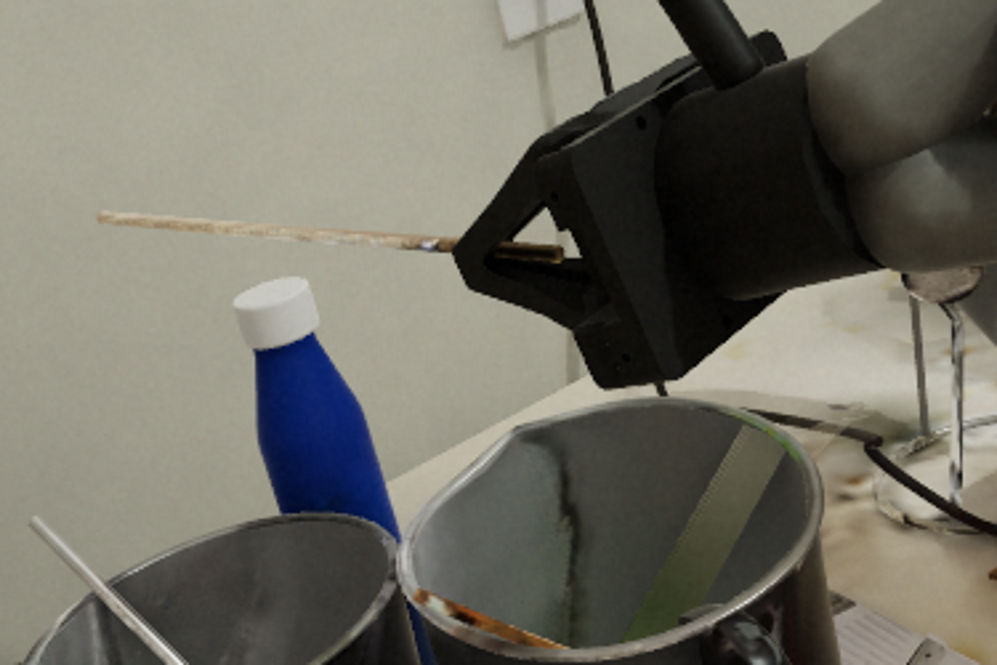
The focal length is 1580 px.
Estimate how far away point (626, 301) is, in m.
0.391
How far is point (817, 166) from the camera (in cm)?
37.1
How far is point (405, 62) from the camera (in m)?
1.072
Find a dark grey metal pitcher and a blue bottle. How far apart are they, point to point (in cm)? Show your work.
Dark grey metal pitcher: at (572, 528), depth ≈ 72.2 cm
Blue bottle: at (299, 421), depth ≈ 73.7 cm
Offset across the image ≈ 13.4 cm
Depth offset = 73.7 - 72.2 = 1.5 cm
Straight-line distance = sqrt(offset across the image^2 + depth offset^2) = sqrt(13.4^2 + 1.5^2) = 13.5 cm
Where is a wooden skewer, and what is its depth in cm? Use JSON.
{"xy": [131, 216], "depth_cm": 61.3}
